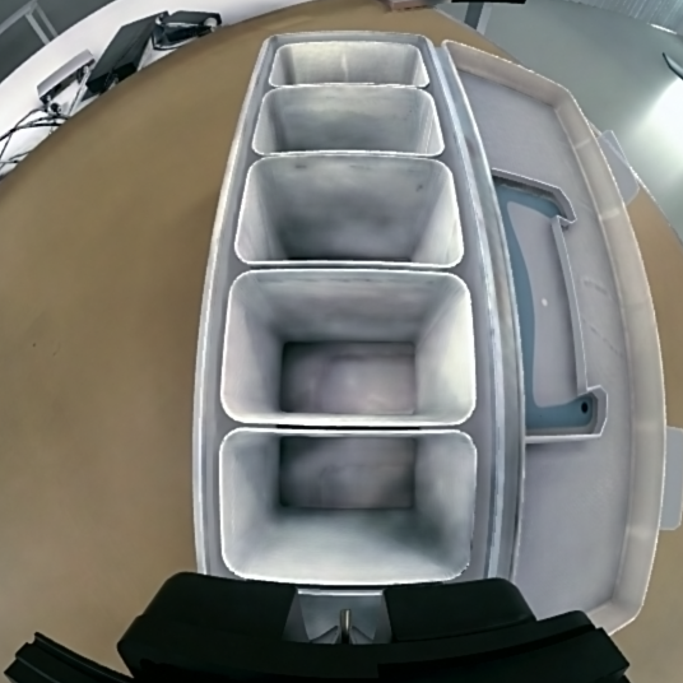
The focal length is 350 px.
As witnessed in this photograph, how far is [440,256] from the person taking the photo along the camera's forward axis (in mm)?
155

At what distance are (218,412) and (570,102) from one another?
0.30 meters

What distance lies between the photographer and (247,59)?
0.30 m

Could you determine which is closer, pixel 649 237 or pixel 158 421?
pixel 158 421

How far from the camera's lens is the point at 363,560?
11.8 cm

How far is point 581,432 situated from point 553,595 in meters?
0.08

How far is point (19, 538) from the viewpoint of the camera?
0.18 meters

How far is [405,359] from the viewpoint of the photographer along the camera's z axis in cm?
21.0

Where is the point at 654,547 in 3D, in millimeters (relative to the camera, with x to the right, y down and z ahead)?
(169, 106, 106)

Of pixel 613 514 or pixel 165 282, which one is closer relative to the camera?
pixel 613 514

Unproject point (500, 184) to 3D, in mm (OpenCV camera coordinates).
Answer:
(83, -84, 156)

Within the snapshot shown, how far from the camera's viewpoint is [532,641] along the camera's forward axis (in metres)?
0.02

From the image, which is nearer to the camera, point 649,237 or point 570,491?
point 570,491

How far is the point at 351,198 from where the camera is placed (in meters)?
0.17

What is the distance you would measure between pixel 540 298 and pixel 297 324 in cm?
12.4

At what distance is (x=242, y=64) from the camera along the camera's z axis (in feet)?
0.97

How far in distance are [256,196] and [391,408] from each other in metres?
0.14
